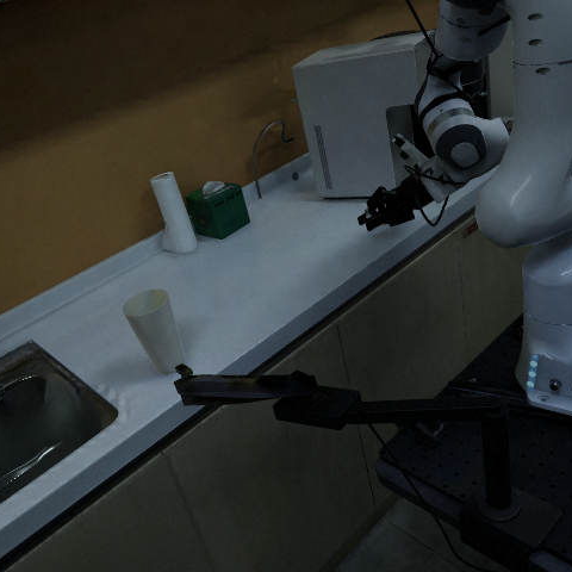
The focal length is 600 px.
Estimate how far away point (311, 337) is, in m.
1.305
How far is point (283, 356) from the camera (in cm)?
125.8
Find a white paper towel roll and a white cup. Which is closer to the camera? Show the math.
White paper towel roll: pixel (184, 236), depth ≈ 157.6 cm
White cup: pixel (159, 337), depth ≈ 107.7 cm
Comparison: 107.7 < 157.6
Closer: white cup
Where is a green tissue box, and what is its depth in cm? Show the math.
Pixel: (224, 203)
Endpoints: (191, 219), (245, 203)
Span in pixels = √((245 - 191)² + (219 - 203)²) = 56 px
Physical span ≈ 15.7 cm
Distance = focal length × physical span / span in pixels = 600 × 15.7 / 56 = 168.2 cm
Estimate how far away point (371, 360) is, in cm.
143.5
